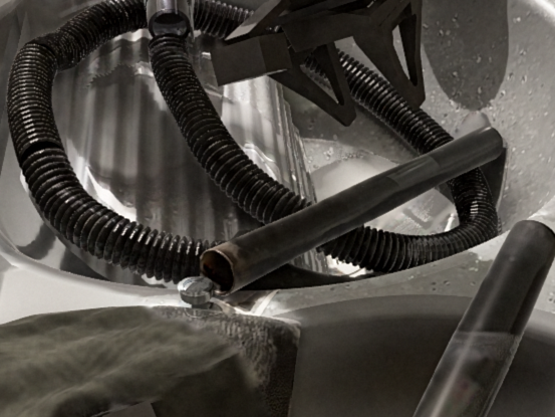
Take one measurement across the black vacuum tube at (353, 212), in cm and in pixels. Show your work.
Physical size ~ 3.3 cm
Endpoints: (342, 189), (360, 225)
Size in the image = sqrt((360 - 342)**2 + (225 - 189)**2) = 40 px
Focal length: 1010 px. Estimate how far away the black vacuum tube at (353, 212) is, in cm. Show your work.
Depth = focal length * physical size / size in the image = 1010 * 3.3 / 40 = 83.3 cm
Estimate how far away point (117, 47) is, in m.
1.041
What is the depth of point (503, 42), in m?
1.040
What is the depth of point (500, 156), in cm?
103.5
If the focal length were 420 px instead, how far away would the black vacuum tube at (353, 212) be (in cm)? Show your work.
Depth = focal length * physical size / size in the image = 420 * 3.3 / 40 = 34.6 cm
